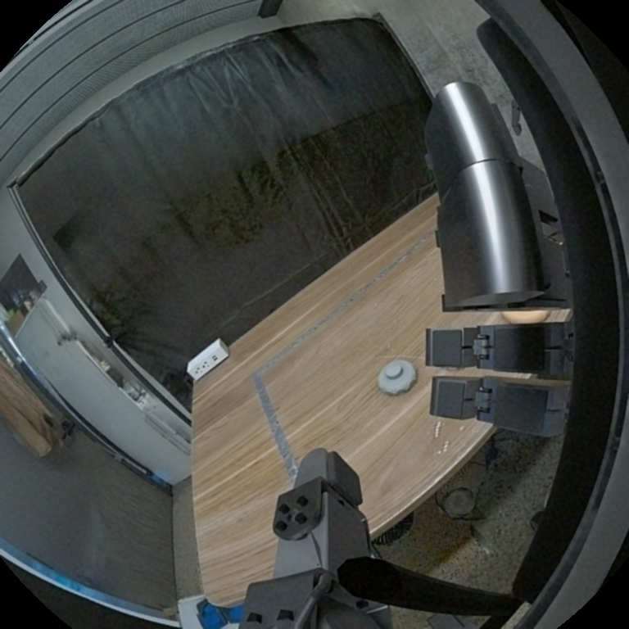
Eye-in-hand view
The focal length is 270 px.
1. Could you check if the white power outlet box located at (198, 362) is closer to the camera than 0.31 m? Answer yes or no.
no
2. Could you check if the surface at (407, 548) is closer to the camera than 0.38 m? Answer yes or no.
no
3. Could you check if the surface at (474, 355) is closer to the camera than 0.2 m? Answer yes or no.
yes
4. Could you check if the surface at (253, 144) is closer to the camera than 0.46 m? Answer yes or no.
no
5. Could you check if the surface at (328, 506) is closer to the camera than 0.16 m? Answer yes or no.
yes
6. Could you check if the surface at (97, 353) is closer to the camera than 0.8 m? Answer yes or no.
no
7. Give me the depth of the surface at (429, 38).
~0.651 m
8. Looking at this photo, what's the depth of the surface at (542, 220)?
~0.065 m
